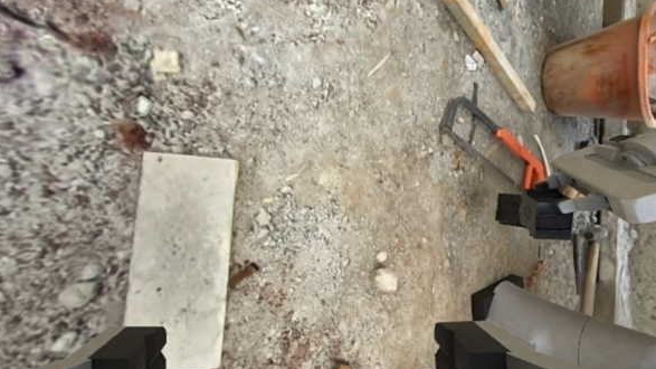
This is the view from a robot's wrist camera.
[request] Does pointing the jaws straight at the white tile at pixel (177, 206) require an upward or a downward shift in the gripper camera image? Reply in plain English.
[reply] From the wrist cam's viewpoint, getting the tool on the white tile means going up.
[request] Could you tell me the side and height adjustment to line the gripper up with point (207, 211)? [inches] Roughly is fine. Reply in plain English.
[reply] The in-plane displacement between the gripper axis and point (207, 211) amounts to 4 in to the left and 1 in up.
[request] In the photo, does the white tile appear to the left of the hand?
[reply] Yes.
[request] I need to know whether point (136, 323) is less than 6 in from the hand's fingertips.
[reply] No.
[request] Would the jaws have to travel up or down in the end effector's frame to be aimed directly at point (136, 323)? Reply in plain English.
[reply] In the end effector's frame, pointing straight at point (136, 323) requires the gripper to move down.
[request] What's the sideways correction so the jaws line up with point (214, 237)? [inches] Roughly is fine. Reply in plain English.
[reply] Seen from the wrist camera, point (214, 237) is offset from the fingertips by 4 in to the left.
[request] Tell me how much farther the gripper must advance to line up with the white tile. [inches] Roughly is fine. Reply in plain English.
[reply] In the gripper's forward direction, the gap from the tips to the white tile measures 9 in.
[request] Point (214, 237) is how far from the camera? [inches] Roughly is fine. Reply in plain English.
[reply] In camera coordinates, point (214, 237) has a depth of 13 in.
